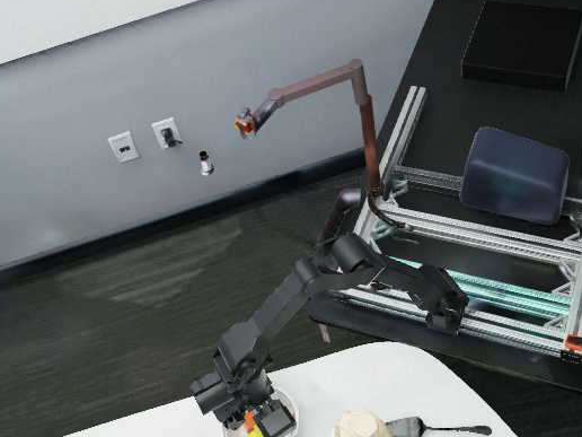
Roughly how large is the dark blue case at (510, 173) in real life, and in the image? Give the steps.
True size ~ 20.4 cm
Edge pixels: (465, 163), (566, 187)
Size in the image = sqrt((566 - 465)**2 + (187 - 163)**2) = 104 px
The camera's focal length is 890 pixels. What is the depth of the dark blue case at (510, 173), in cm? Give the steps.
Distance from the camera = focal length * true size / size in the image = 890 * 20.4 / 104 = 174.6 cm
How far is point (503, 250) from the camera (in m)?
1.860
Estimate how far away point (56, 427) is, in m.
2.679
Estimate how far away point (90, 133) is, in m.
2.725
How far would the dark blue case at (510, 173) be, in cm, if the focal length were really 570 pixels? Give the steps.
Distance from the camera = focal length * true size / size in the image = 570 * 20.4 / 104 = 111.8 cm
